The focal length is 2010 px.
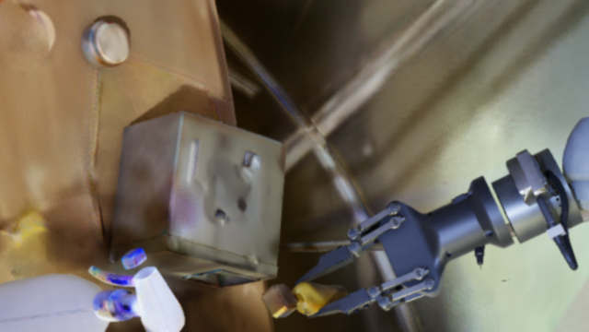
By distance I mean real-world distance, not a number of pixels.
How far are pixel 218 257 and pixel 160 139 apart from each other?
0.430 ft

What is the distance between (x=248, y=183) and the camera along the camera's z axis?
203.8 cm

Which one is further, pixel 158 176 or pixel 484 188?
pixel 158 176

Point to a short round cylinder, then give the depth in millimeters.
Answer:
(103,35), 2026 millimeters

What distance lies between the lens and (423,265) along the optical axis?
1.82m

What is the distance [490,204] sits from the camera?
5.907 ft

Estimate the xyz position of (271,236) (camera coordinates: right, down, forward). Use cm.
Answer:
(-2.4, 7.2, 205.1)

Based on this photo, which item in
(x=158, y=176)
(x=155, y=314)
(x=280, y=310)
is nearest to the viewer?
(x=155, y=314)

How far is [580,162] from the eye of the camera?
5.876 feet

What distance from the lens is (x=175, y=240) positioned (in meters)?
1.96

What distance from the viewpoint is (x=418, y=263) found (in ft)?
5.98

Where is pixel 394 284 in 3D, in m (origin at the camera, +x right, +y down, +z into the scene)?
(0.090, 0.107, 1.817)

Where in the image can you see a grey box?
(231, 174)

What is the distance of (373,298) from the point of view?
183.2 cm

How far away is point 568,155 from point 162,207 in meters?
0.41

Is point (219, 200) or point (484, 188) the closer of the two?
point (484, 188)

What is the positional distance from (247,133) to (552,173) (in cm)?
37.8

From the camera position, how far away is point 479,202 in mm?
1806

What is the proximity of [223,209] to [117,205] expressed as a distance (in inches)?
4.32
